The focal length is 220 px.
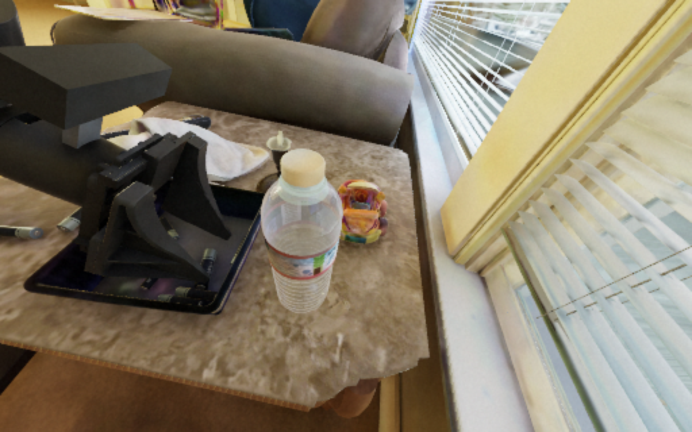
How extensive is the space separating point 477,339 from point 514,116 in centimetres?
32.2

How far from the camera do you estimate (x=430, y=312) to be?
494 millimetres

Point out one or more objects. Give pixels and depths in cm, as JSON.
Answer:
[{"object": "clear plastic bottle", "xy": [303, 259], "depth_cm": 16.3}, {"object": "battery", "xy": [8, 231], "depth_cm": 26.1}, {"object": "book", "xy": [116, 16], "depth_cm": 49.0}]

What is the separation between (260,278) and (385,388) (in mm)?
600

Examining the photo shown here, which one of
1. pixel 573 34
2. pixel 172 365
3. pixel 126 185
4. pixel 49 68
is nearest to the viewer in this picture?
pixel 49 68

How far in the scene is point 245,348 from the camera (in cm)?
22.7

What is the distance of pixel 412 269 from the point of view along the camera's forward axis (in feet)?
1.059

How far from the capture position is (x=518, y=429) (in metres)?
0.247

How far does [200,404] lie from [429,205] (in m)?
0.817

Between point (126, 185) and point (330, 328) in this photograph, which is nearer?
point (126, 185)

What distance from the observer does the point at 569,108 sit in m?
0.224

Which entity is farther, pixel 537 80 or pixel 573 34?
pixel 537 80

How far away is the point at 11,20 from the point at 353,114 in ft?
1.624

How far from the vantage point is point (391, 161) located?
1.712 feet

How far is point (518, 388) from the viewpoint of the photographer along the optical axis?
0.275m

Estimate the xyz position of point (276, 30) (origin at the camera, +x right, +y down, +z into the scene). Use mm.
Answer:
(-190, -507, 592)

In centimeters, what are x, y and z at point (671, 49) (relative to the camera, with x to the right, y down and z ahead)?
(25.5, -13.1, 17.0)

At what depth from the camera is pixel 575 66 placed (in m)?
0.228
